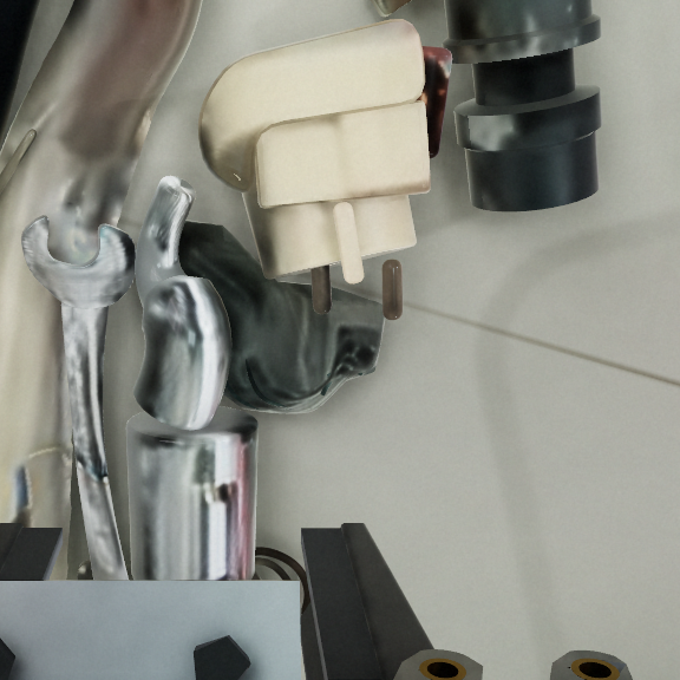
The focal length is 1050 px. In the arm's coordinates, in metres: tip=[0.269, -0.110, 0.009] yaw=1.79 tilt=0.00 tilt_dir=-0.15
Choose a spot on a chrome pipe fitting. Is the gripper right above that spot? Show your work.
Chrome pipe fitting: at (213, 496)
Going straight down, the gripper lands at: (190, 493)
Offset right in the picture ≈ 0.006 m
Offset up in the picture ≈ -0.001 m
Picture right, in the arm's axes = (cos(yaw), sin(yaw)) = (cos(1.79), sin(1.79)) = (-0.217, 0.976)
Picture up, in the arm's axes = (-sin(yaw), cos(yaw)) = (-0.976, -0.217)
Move = offset right × picture right + offset up × picture up = 0.006 × (-0.217, 0.976) + (-0.001) × (-0.976, -0.217) = (0.000, 0.006) m
Target = tip + move = (0.269, -0.110) + (0.000, 0.006) = (0.269, -0.104) m
Length of the move = √(0.000² + 0.006²) = 0.006 m
Lined up (within 0.02 m)? 0.006 < 0.02, so yes
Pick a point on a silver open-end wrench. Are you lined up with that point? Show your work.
Silver open-end wrench: at (89, 322)
Going straight down, the gripper lands at: (190, 493)
Offset right in the picture ≈ -0.025 m
Offset up in the picture ≈ 0.036 m
Picture right, in the arm's axes = (cos(yaw), sin(yaw)) = (cos(1.79), sin(1.79)) = (-0.217, 0.976)
Picture up, in the arm's axes = (-sin(yaw), cos(yaw)) = (-0.976, -0.217)
Move = offset right × picture right + offset up × picture up = -0.025 × (-0.217, 0.976) + 0.036 × (-0.976, -0.217) = (-0.030, -0.032) m
Target = tip + move = (0.269, -0.110) + (-0.030, -0.032) = (0.239, -0.142) m
Length of the move = √((-0.030)² + (-0.032)²) = 0.044 m
Lined up (within 0.02 m)? 0.044 ≥ 0.02, so no
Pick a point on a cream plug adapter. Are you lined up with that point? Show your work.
Cream plug adapter: at (361, 99)
Going straight down, the gripper lands at: (190, 493)
Offset right in the picture ≈ 0.036 m
Offset up in the picture ≈ 0.089 m
Picture right, in the arm's axes = (cos(yaw), sin(yaw)) = (cos(1.79), sin(1.79)) = (-0.217, 0.976)
Picture up, in the arm's axes = (-sin(yaw), cos(yaw)) = (-0.976, -0.217)
Move = offset right × picture right + offset up × picture up = 0.036 × (-0.217, 0.976) + 0.089 × (-0.976, -0.217) = (-0.095, 0.016) m
Target = tip + move = (0.269, -0.110) + (-0.095, 0.016) = (0.174, -0.094) m
Length of the move = √((-0.095)² + 0.016²) = 0.096 m
Lined up (within 0.02 m)? 0.096 ≥ 0.02, so no
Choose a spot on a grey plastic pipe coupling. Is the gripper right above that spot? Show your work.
Grey plastic pipe coupling: at (531, 57)
Going straight down, the gripper lands at: (190, 493)
Offset right in the picture ≈ 0.073 m
Offset up in the picture ≈ 0.098 m
Picture right, in the arm's axes = (cos(yaw), sin(yaw)) = (cos(1.79), sin(1.79)) = (-0.217, 0.976)
Picture up, in the arm's axes = (-sin(yaw), cos(yaw)) = (-0.976, -0.217)
Move = offset right × picture right + offset up × picture up = 0.073 × (-0.217, 0.976) + 0.098 × (-0.976, -0.217) = (-0.111, 0.050) m
Target = tip + move = (0.269, -0.110) + (-0.111, 0.050) = (0.158, -0.060) m
Length of the move = √((-0.111)² + 0.050²) = 0.122 m
Lined up (within 0.02 m)? 0.122 ≥ 0.02, so no
